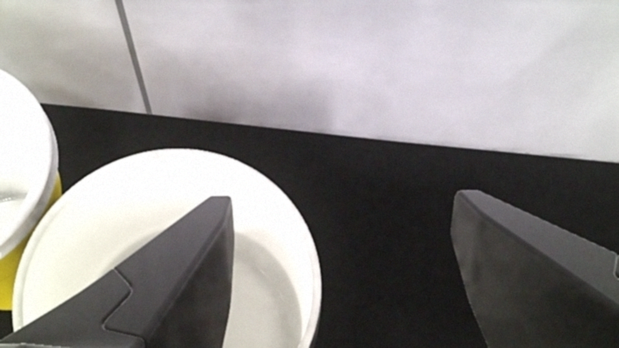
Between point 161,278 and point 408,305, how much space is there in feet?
0.641

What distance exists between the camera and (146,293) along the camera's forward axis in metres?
0.069

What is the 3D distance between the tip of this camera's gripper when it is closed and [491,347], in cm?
3.5

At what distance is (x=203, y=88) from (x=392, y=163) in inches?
3.83

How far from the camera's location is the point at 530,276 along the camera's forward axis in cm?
8.3

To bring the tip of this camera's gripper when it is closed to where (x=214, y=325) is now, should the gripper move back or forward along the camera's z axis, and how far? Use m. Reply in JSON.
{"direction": "back", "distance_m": 0.022}

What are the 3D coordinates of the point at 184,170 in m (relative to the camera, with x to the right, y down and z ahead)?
(-0.041, -0.001, 0.186)

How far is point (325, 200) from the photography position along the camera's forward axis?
27.0 centimetres

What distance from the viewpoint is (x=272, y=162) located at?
0.902 feet

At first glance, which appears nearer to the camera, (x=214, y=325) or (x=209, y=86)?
(x=214, y=325)

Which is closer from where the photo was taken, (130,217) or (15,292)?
(15,292)

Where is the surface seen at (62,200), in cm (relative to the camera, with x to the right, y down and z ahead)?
(-7.0, 0.7, 16.3)

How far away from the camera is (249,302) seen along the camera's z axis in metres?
0.240

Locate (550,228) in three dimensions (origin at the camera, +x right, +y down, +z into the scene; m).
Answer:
(0.037, 0.008, 0.089)

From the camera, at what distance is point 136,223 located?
220mm

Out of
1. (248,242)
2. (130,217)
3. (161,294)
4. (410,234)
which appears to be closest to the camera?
(161,294)

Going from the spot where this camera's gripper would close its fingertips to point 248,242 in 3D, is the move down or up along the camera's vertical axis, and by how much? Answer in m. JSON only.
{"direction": "down", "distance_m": 0.020}

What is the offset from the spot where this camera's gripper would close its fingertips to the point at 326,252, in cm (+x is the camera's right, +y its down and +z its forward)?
(0.1, 2.7, 14.6)

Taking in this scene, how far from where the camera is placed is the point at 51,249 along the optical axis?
6.76 inches

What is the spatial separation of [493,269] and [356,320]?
16.2 centimetres

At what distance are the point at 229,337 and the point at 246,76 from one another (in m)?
0.110

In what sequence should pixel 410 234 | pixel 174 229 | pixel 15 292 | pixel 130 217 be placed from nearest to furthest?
pixel 174 229 < pixel 15 292 < pixel 130 217 < pixel 410 234

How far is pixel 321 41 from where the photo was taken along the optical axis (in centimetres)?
22.3

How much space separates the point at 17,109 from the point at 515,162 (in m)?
0.224

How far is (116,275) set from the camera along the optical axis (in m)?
0.074

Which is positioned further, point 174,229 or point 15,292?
point 15,292

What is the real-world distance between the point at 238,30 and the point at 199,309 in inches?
6.19
